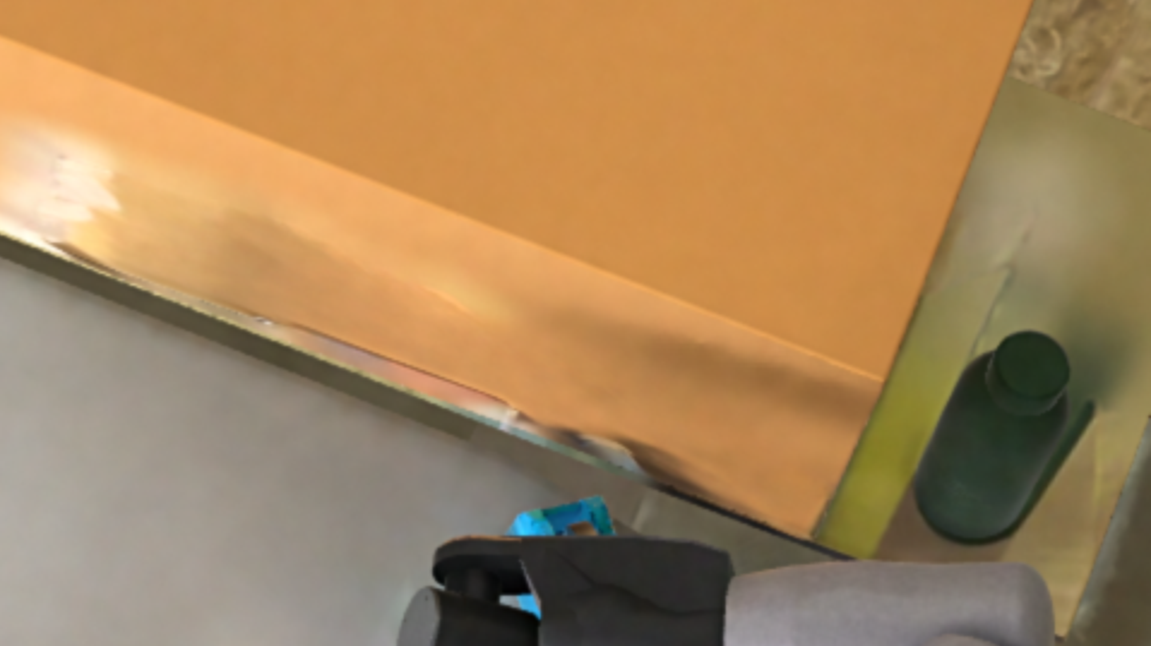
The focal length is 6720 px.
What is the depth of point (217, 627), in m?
4.47
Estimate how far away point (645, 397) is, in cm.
433.0
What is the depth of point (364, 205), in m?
4.19
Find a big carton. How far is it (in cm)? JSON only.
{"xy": [532, 56], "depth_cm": 417.3}
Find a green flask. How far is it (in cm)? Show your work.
Position in the image: (955, 488)
Endpoints: (944, 406), (1050, 458)
Size in pixels = √((1050 − 944)² + (458 − 406)²) = 118 px
Physical size ≈ 7.6 cm
Depth = focal length × physical size ÷ size in pixels = 6720 × 7.6 ÷ 118 = 432.8 cm
